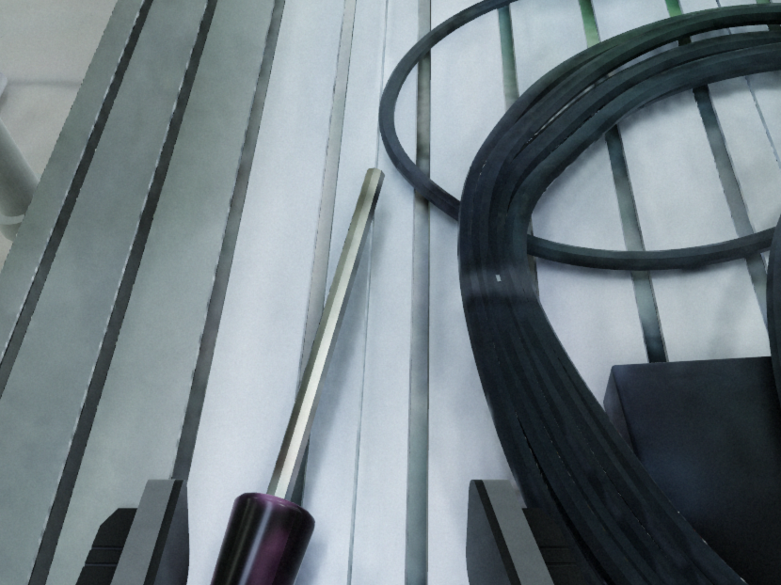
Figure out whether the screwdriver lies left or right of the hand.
left

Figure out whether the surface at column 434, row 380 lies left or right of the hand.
right

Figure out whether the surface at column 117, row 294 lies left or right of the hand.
left

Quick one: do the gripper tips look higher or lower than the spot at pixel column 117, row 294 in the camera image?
lower

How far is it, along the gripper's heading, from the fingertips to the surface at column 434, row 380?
2.4 in

